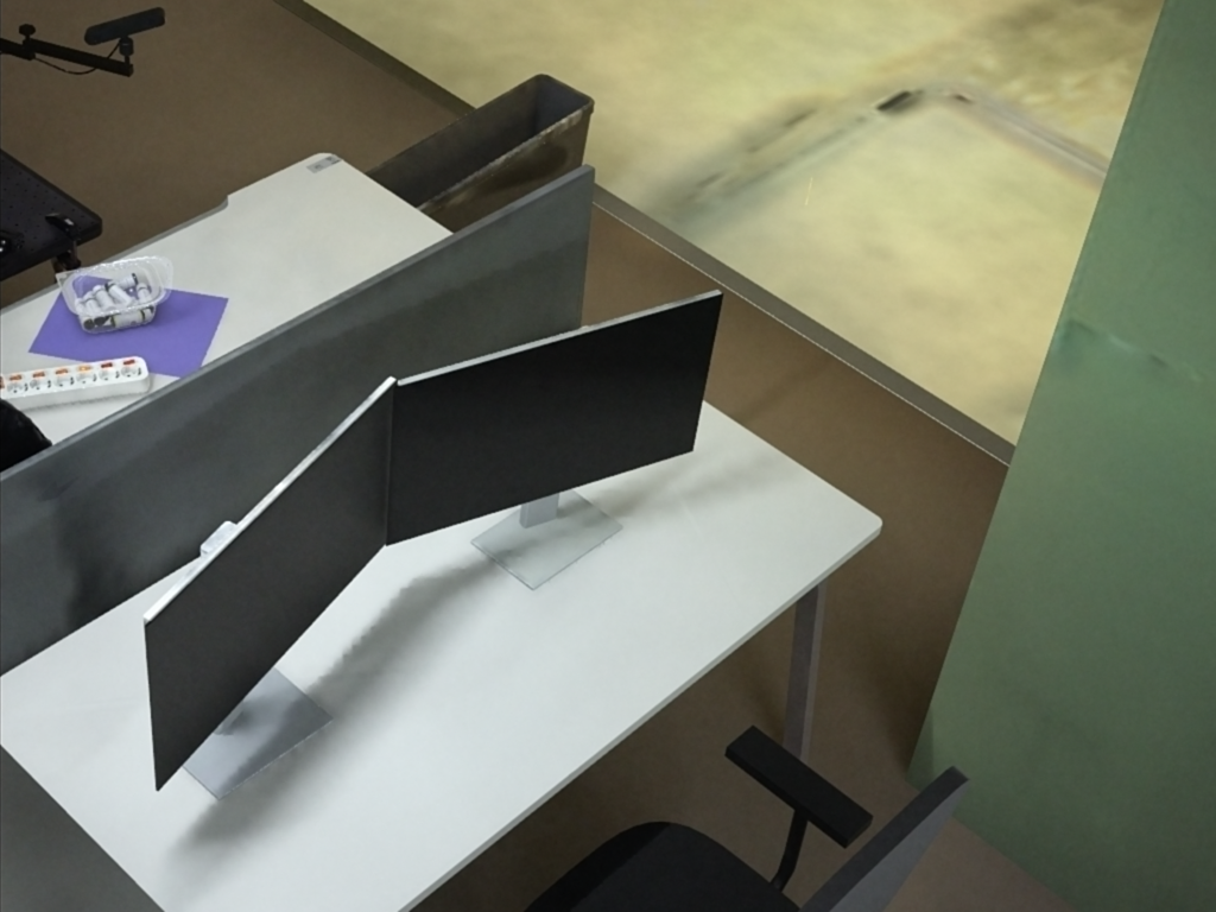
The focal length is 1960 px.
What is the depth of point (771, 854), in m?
4.001
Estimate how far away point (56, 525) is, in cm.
311.9
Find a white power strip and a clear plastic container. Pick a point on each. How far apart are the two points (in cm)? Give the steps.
White power strip: at (113, 372), depth ≈ 373.8 cm
Clear plastic container: at (130, 298), depth ≈ 377.5 cm
Offset across the image ≈ 14.5 cm
Depth offset = 377.5 - 373.8 = 3.7 cm
Straight-line distance = √(offset across the image² + depth offset²) = √(14.5² + 3.7²) = 15.0 cm
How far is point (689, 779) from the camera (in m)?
4.119
